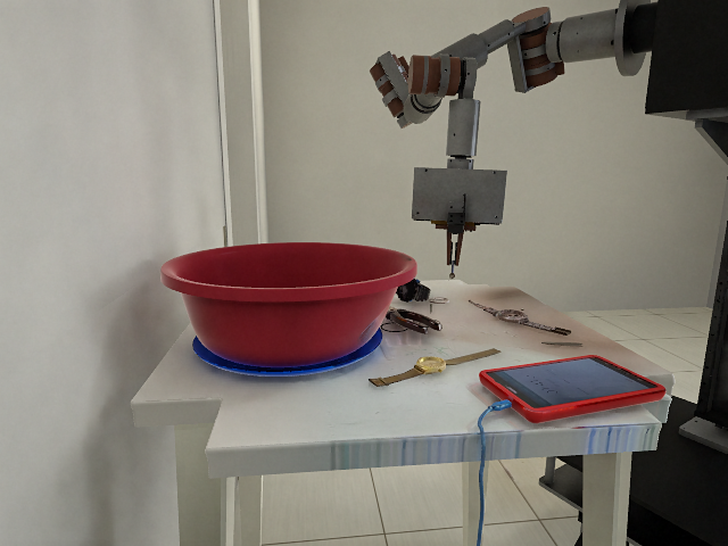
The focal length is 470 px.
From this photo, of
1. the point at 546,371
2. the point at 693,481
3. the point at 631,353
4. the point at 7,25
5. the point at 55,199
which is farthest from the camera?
the point at 693,481

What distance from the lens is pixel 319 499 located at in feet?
4.728

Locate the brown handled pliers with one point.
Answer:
(399,319)

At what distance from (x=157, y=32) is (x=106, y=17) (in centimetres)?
22.2

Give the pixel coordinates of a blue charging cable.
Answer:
(504, 405)

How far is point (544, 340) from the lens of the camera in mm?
730

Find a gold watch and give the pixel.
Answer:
[420,369]

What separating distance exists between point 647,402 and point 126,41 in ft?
2.602

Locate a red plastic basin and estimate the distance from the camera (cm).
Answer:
(266, 320), 54.5 cm

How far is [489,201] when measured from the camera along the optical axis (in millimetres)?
742

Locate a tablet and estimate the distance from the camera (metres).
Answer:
(573, 375), 0.566 metres

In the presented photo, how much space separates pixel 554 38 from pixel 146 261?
0.958 metres

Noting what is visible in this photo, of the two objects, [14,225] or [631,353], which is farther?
[631,353]

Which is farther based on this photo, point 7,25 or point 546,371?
point 546,371

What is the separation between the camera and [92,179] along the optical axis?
0.526m

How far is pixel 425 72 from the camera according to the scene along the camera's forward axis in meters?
0.701

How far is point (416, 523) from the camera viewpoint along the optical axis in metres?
1.345

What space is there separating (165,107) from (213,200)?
421 mm

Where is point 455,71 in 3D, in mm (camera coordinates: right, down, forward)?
(136, -301, 702)

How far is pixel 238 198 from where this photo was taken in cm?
226.6

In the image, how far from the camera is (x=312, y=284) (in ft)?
2.743

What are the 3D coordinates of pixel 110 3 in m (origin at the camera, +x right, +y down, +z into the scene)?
(-0.315, -0.335, 0.587)

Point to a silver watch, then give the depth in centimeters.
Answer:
[506, 313], 85.2 centimeters
